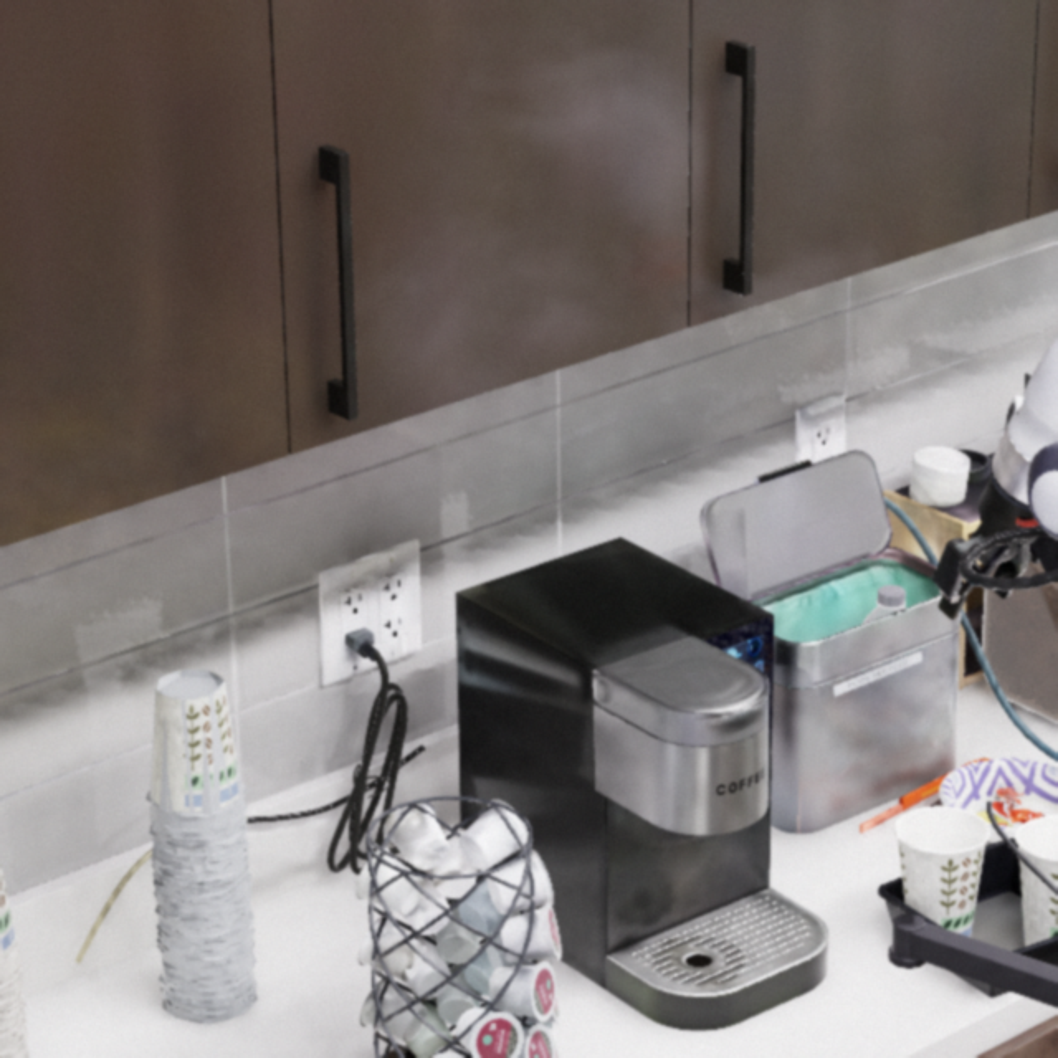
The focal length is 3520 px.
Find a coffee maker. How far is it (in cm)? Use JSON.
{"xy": [557, 665], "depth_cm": 318.2}
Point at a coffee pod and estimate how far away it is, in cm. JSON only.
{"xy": [541, 926], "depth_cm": 299.6}
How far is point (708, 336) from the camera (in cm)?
359.8
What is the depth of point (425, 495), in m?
3.413
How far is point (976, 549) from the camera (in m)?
3.204
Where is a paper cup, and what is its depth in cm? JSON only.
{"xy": [953, 870], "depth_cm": 326.4}
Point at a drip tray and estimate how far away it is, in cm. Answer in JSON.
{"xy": [784, 962], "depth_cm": 322.9}
